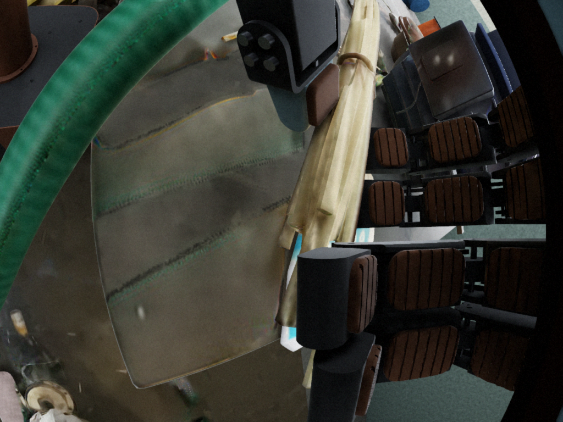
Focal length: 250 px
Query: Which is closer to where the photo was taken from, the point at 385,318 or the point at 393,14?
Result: the point at 385,318
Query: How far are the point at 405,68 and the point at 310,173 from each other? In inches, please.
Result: 9.4 inches
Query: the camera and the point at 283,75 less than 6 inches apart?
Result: yes
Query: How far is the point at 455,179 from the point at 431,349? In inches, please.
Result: 2.5 inches
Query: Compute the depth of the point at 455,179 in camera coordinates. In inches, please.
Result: 3.2 inches
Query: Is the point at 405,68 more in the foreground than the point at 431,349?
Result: no
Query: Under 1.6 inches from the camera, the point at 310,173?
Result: no
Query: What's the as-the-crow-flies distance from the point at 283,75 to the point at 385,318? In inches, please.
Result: 3.1 inches
